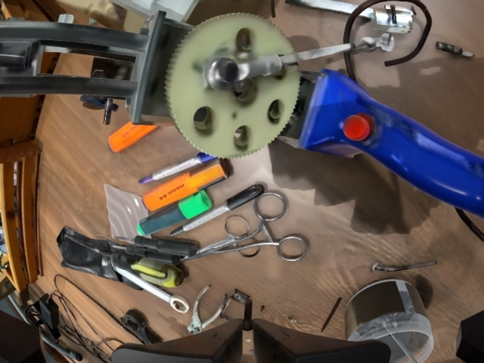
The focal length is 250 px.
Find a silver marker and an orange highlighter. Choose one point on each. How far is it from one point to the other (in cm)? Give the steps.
Silver marker: pixel (203, 218), depth ≈ 27.0 cm
Orange highlighter: pixel (206, 178), depth ≈ 24.7 cm
Offset across the image ≈ 4.5 cm
Depth offset = 27.0 - 24.7 = 2.3 cm
Total distance = sqrt(offset across the image^2 + depth offset^2) = sqrt(4.5^2 + 2.3^2) = 5.1 cm
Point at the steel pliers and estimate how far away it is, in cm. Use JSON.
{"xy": [194, 324], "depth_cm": 33.3}
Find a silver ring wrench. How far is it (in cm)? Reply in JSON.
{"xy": [152, 289], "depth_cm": 34.4}
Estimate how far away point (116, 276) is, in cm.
36.1
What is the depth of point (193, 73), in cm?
10.4
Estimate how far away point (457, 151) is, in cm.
9.5
